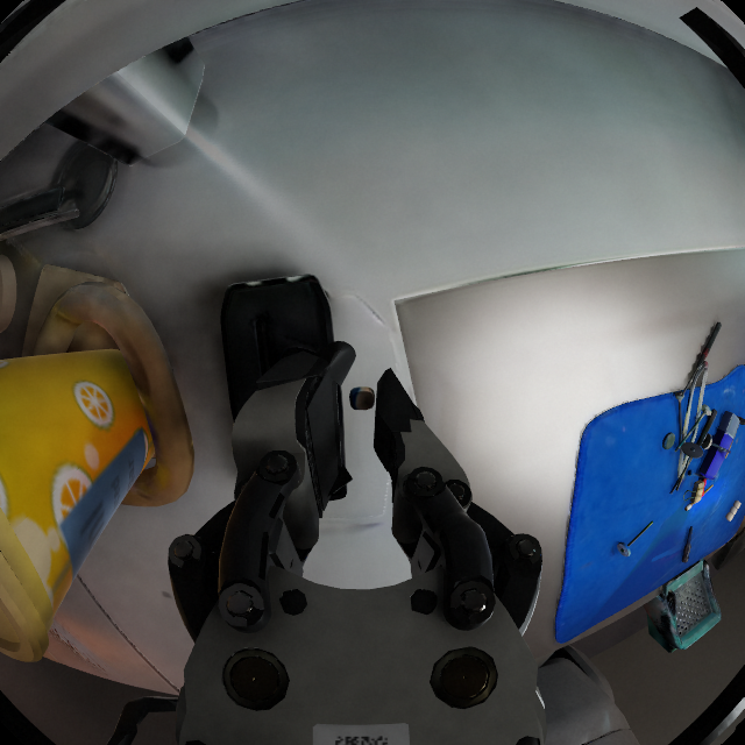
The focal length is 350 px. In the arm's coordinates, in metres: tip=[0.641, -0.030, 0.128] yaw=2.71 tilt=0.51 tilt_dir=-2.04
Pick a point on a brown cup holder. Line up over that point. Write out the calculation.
Brown cup holder: pixel (59, 323)
Going straight down, the gripper lands at: (360, 364)
Offset right in the picture ≈ -0.158 m
Offset up in the picture ≈ 0.031 m
Picture right, in the arm's axes = (cos(yaw), sin(yaw)) = (cos(2.71), sin(2.71)) = (-0.908, 0.418)
Picture up, in the arm's axes = (-sin(yaw), cos(yaw)) = (-0.418, -0.908)
Move = offset right × picture right + offset up × picture up = -0.158 × (-0.908, 0.418) + 0.031 × (-0.418, -0.908) = (0.131, -0.094) m
Target = tip + move = (0.641, -0.030) + (0.131, -0.094) = (0.772, -0.124) m
Distance to move = √(0.131² + (-0.094)²) = 0.161 m
Lined up before the move (within 0.02 m)? 0.161 ≥ 0.02, so no
